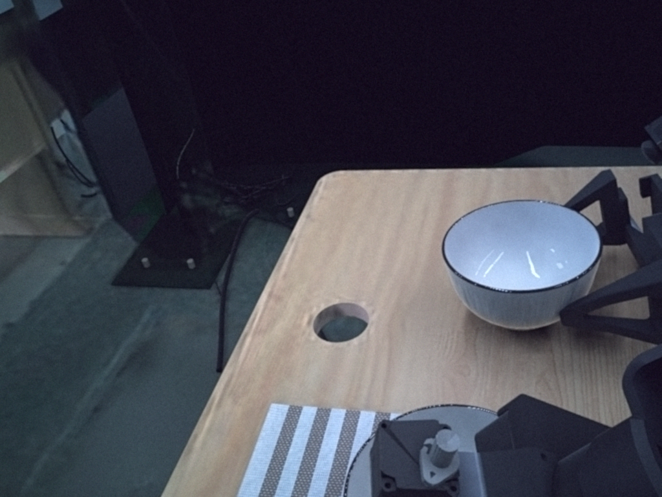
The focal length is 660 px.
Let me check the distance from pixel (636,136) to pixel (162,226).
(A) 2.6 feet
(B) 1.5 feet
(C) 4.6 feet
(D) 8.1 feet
(C)
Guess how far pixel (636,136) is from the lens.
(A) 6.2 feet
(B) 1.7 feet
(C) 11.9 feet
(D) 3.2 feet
(A)
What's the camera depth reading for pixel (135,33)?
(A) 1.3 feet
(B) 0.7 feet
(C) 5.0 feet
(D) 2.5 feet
(C)
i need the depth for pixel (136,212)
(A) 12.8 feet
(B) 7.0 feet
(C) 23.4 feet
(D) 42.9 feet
(B)
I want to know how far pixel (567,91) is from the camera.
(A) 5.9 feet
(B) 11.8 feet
(A)
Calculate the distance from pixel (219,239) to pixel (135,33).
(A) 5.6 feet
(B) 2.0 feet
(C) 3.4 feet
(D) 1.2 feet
(B)
